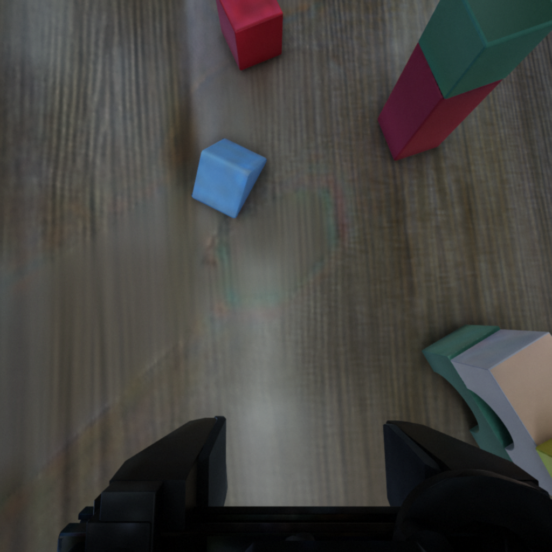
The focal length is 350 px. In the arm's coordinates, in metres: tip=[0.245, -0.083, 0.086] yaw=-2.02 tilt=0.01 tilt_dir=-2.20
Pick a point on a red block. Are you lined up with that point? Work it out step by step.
Red block: at (422, 113)
Where the gripper would land: (291, 398)
Error right in the picture: about 0.062 m
Error up in the picture: about 0.142 m
Picture right, in the arm's axes = (cos(yaw), sin(yaw)) = (cos(-2.02), sin(-2.02)) = (-0.434, -0.901)
Picture up, in the arm's axes = (-sin(yaw), cos(yaw)) = (0.901, -0.434)
Move = error right * picture right + error up * picture up = 0.062 * (-0.434, -0.901) + 0.142 * (0.901, -0.434) = (0.101, -0.117) m
Target = tip + move = (0.245, -0.083) + (0.101, -0.117) = (0.346, -0.200) m
Distance to move = sqrt(0.101^2 + (-0.117)^2) = 0.155 m
Lined up (within 0.02 m)? 0.155 >= 0.02, so no
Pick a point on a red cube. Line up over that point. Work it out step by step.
Red cube: at (253, 35)
Where the gripper would land: (291, 398)
Error right in the picture: about -0.021 m
Error up in the picture: about 0.200 m
Picture right, in the arm's axes = (cos(yaw), sin(yaw)) = (cos(-2.02), sin(-2.02)) = (-0.434, -0.901)
Picture up, in the arm's axes = (-sin(yaw), cos(yaw)) = (0.901, -0.434)
Move = error right * picture right + error up * picture up = -0.021 * (-0.434, -0.901) + 0.200 * (0.901, -0.434) = (0.189, -0.068) m
Target = tip + move = (0.245, -0.083) + (0.189, -0.068) = (0.434, -0.151) m
Distance to move = sqrt(0.189^2 + (-0.068)^2) = 0.201 m
Lined up before moving (within 0.02 m)? 0.201 >= 0.02, so no
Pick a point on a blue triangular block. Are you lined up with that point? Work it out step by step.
Blue triangular block: at (222, 162)
Where the gripper would land: (291, 398)
Error right in the picture: about -0.037 m
Error up in the picture: about 0.128 m
Picture right, in the arm's axes = (cos(yaw), sin(yaw)) = (cos(-2.02), sin(-2.02)) = (-0.434, -0.901)
Picture up, in the arm's axes = (-sin(yaw), cos(yaw)) = (0.901, -0.434)
Move = error right * picture right + error up * picture up = -0.037 * (-0.434, -0.901) + 0.128 * (0.901, -0.434) = (0.131, -0.022) m
Target = tip + move = (0.245, -0.083) + (0.131, -0.022) = (0.376, -0.105) m
Distance to move = sqrt(0.131^2 + (-0.022)^2) = 0.133 m
Lined up (within 0.02 m)? 0.133 >= 0.02, so no
